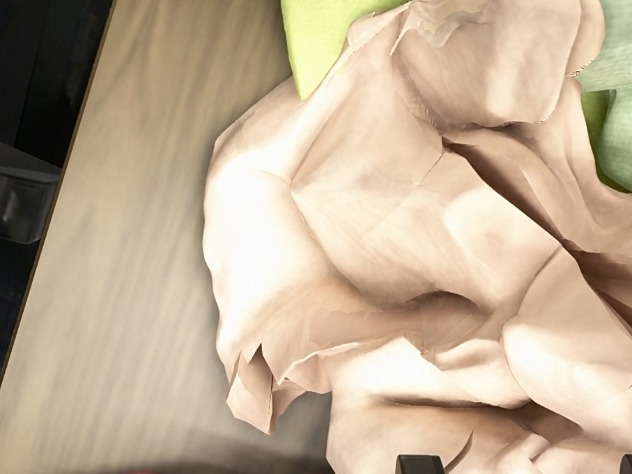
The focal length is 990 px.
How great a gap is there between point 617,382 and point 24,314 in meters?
0.223

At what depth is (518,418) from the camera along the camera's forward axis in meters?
0.291

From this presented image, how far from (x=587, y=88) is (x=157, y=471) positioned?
20.9 cm

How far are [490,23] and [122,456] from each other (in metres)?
0.209

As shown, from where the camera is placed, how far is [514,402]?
280 millimetres

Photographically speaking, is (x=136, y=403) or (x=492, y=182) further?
(x=136, y=403)

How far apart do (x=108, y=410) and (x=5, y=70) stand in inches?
29.55

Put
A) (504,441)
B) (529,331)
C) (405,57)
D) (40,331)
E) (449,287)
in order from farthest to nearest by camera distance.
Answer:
(40,331) > (405,57) > (449,287) > (504,441) > (529,331)

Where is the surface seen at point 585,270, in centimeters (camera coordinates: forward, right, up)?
(30.5, 8.4, -1.0)

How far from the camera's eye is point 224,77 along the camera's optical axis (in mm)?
349

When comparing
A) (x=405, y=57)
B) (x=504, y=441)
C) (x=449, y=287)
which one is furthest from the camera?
(x=405, y=57)

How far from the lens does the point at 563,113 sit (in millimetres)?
305

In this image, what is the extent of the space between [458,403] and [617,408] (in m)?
0.061

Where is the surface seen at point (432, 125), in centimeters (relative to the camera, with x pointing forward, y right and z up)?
(33.0, 3.9, 3.7)

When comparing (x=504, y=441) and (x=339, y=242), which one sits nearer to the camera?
(x=504, y=441)

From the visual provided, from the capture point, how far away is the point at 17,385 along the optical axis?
371 millimetres

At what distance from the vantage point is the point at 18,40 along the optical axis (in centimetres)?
103.4

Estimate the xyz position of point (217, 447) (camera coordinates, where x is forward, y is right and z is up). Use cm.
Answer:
(37.1, -3.7, -7.9)

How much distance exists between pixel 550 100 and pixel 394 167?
0.165ft

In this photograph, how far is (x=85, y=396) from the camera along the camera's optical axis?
0.370 m

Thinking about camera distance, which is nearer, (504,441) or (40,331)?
(504,441)

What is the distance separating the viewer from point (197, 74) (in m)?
0.349

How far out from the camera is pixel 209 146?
13.89 inches
